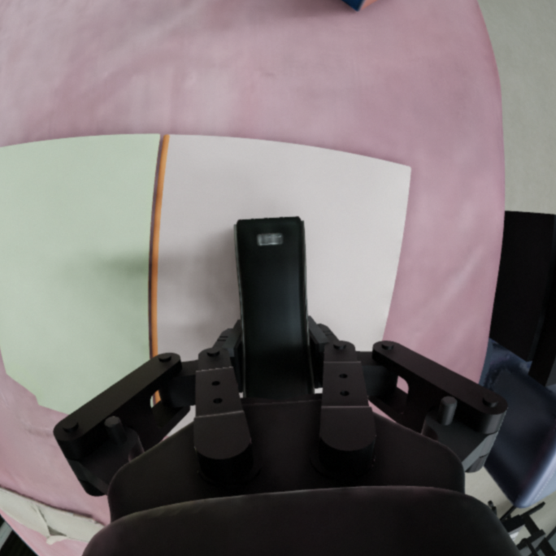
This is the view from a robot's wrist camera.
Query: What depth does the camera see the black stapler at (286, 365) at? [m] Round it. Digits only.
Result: 0.12
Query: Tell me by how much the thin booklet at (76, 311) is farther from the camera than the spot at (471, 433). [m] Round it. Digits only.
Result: 0.11
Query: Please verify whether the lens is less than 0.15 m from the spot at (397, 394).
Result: Yes.
